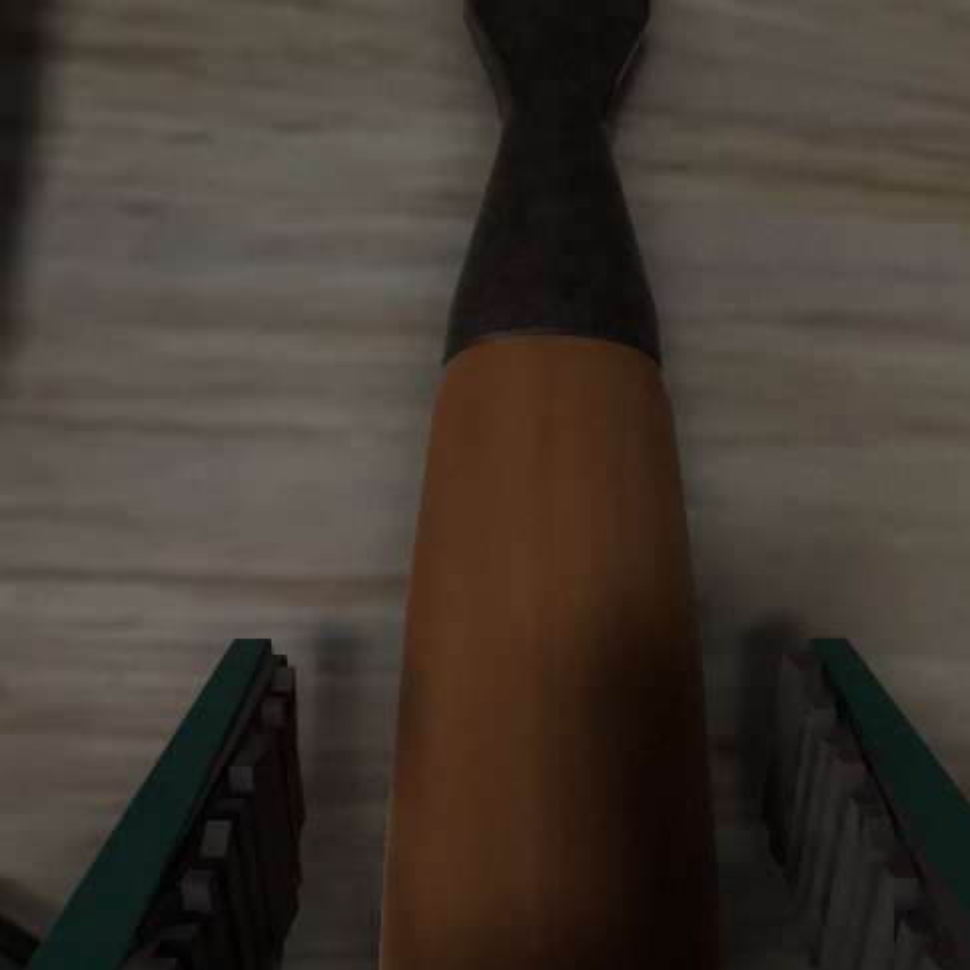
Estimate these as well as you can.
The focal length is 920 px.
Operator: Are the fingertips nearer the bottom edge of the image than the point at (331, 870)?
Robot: no
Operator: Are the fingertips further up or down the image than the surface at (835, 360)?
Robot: down
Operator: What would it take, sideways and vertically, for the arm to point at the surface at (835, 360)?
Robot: right: 44 mm / up: 32 mm
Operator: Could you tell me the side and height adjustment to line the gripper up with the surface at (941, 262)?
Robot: right: 61 mm / up: 45 mm
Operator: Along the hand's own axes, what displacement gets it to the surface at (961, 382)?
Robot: right: 64 mm / up: 28 mm / forward: 47 mm
